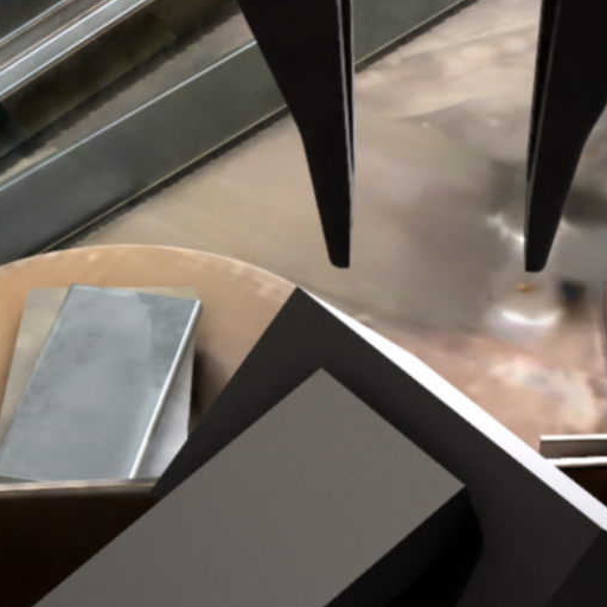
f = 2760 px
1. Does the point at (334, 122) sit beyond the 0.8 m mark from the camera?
no
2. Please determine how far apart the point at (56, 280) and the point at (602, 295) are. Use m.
approximately 0.159 m
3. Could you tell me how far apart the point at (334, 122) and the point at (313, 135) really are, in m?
approximately 0.005 m
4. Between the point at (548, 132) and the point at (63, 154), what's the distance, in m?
approximately 0.363 m
